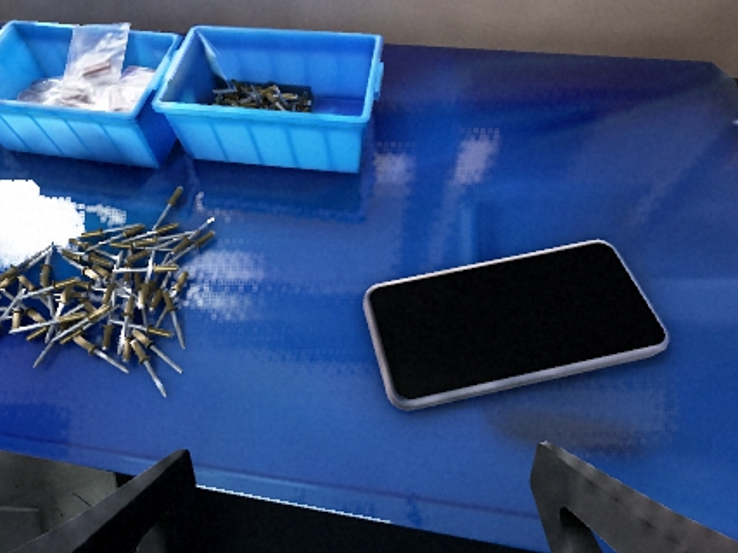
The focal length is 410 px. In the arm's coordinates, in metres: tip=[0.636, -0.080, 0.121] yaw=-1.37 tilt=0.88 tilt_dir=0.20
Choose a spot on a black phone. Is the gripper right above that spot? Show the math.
Black phone: pixel (477, 344)
Spot straight below the gripper: (356, 491)
Error right in the image ~ 0.071 m
Error up in the image ~ 0.076 m
Image right, in the arm's axes = (cos(yaw), sin(yaw)) = (cos(-1.37), sin(-1.37)) = (0.199, -0.980)
Image up, in the arm's axes = (-sin(yaw), cos(yaw)) = (0.980, 0.199)
Move = error right * image right + error up * image up = 0.071 * (0.199, -0.980) + 0.076 * (0.980, 0.199) = (0.089, -0.054) m
New position = tip + move = (0.636, -0.080) + (0.089, -0.054) = (0.725, -0.134) m
Distance to move = sqrt(0.089**2 + (-0.054)**2) = 0.104 m
Lined up (within 0.02 m)? 0.104 >= 0.02, so no
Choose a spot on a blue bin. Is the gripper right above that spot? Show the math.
Blue bin: pixel (261, 59)
Spot straight below the gripper: (356, 491)
Error right in the image ~ -0.070 m
Error up in the image ~ 0.314 m
Image right, in the arm's axes = (cos(yaw), sin(yaw)) = (cos(-1.37), sin(-1.37)) = (0.199, -0.980)
Image up, in the arm's axes = (-sin(yaw), cos(yaw)) = (0.980, 0.199)
Move = error right * image right + error up * image up = -0.070 * (0.199, -0.980) + 0.314 * (0.980, 0.199) = (0.294, 0.131) m
New position = tip + move = (0.636, -0.080) + (0.294, 0.131) = (0.930, 0.051) m
Distance to move = sqrt(0.294**2 + 0.131**2) = 0.322 m
Lined up (within 0.02 m)? 0.322 >= 0.02, so no
